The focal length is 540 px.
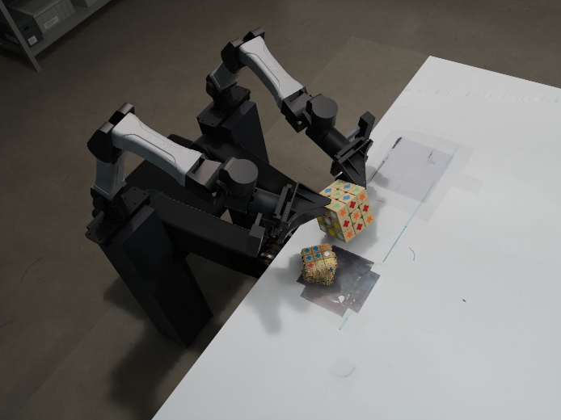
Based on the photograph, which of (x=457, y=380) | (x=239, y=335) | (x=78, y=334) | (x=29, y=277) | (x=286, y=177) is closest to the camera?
(x=457, y=380)

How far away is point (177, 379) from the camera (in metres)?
1.890

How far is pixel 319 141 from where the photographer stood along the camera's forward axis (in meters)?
1.240

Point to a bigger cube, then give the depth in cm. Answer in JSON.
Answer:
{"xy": [344, 212], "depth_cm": 113.7}

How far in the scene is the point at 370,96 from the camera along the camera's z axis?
8.830ft

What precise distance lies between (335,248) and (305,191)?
0.617 ft

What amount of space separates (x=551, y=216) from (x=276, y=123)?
5.418 ft

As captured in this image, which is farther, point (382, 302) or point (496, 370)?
point (382, 302)

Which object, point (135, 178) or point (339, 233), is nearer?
point (339, 233)

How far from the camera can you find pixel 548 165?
1.288 meters

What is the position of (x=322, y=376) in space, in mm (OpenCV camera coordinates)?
(80, 322, 1040)

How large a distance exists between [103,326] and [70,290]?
249 mm

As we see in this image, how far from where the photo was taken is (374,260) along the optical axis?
118.9 centimetres

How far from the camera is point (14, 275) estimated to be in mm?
2290

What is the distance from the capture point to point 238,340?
3.656 feet

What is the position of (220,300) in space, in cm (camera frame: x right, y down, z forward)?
(-23.0, 34.4, 206.8)

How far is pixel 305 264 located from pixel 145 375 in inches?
41.38

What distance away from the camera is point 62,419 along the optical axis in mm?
1858
